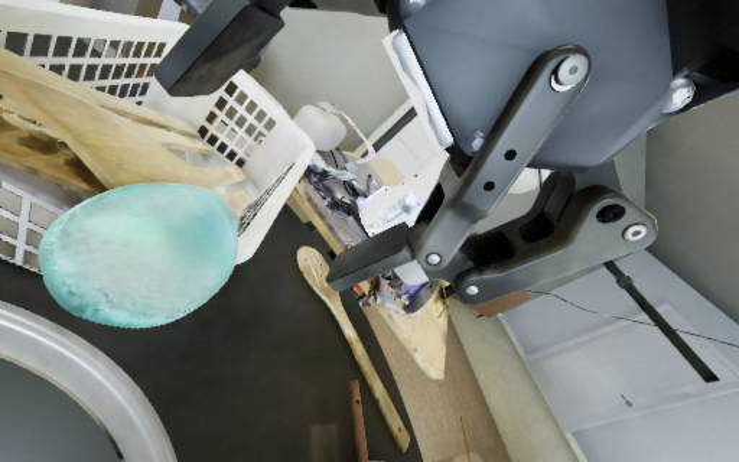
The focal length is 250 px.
- From the camera, how far is the point at 365,127?
- 176.2 centimetres
- depth of the point at 70,223
- 8.1 centimetres
- How much extra distance from the camera does the slotted wooden utensil near 364,363 have compared with the teal utensil near 101,266?
- 26.2 centimetres
- Distance from camera: which is greater, the wooden spoon near 361,439 or the point at 277,452?
- the wooden spoon near 361,439
